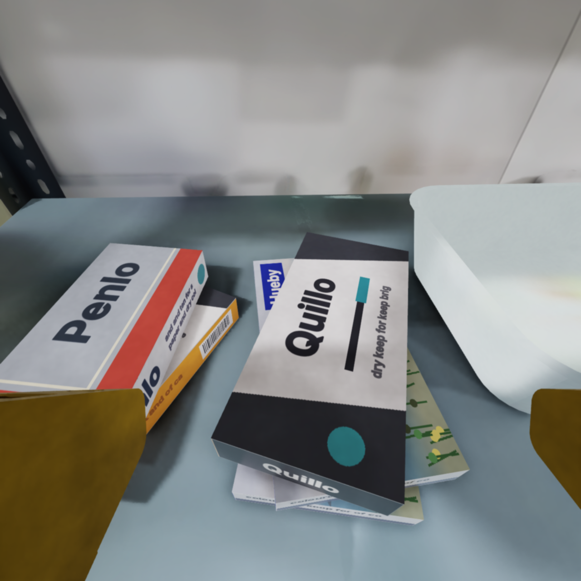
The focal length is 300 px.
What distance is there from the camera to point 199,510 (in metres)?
0.142

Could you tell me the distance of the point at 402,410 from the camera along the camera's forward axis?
12.5cm

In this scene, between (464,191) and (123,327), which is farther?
(464,191)

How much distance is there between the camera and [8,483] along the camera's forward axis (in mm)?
36

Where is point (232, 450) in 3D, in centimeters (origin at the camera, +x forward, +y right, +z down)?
(11.8, -2.3, 6.3)

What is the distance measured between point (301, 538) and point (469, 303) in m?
0.158

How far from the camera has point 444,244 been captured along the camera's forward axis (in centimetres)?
19.8

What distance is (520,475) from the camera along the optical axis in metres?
0.156

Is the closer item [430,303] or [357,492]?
[357,492]

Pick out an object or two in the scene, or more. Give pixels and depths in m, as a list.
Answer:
- pen box (219, 312): 0.203 m

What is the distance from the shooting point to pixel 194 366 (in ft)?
0.624

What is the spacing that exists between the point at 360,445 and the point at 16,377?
157 mm

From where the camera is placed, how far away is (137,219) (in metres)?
0.324

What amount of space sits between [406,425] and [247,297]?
0.488ft

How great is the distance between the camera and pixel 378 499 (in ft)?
0.350

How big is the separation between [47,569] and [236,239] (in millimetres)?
277

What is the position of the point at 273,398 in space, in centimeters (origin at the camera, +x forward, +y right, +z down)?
(12.7, -0.7, 4.6)
